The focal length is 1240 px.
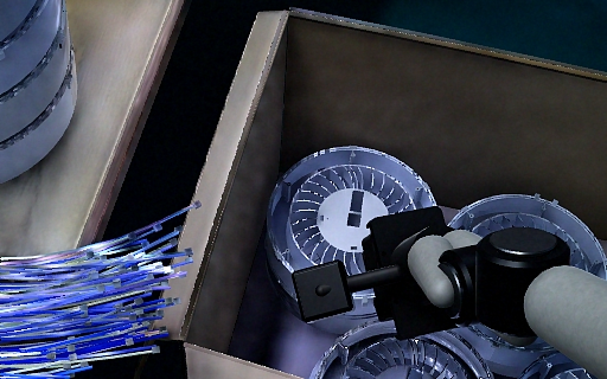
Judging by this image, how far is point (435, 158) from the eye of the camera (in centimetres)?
118.2

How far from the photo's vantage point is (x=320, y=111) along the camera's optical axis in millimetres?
1156

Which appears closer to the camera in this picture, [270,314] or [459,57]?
[459,57]

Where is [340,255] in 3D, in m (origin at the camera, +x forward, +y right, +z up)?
(1.130, 0.034, -0.060)

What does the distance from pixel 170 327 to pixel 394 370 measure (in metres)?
0.270

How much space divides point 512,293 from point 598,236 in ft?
1.433

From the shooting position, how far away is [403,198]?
116.5 cm

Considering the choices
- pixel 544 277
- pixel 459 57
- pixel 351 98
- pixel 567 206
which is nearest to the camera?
pixel 544 277

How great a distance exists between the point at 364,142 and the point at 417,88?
4.36 inches

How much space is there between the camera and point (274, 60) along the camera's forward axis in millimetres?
1025

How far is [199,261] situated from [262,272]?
0.292m

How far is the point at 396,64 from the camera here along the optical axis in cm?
107.0

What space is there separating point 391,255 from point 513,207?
214mm

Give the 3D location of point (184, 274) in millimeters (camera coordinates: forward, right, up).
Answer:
(771, -74, -53)

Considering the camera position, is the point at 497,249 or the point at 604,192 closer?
the point at 497,249

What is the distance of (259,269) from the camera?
120.5 cm

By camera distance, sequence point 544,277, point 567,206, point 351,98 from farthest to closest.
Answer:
point 567,206
point 351,98
point 544,277

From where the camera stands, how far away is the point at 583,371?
3.533 feet

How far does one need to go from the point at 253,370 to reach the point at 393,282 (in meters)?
0.164

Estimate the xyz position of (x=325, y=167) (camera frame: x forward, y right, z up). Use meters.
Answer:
(1.198, 0.021, 0.021)

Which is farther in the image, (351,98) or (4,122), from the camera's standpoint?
(351,98)

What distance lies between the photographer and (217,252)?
0.958 m

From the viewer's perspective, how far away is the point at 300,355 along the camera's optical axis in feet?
3.813
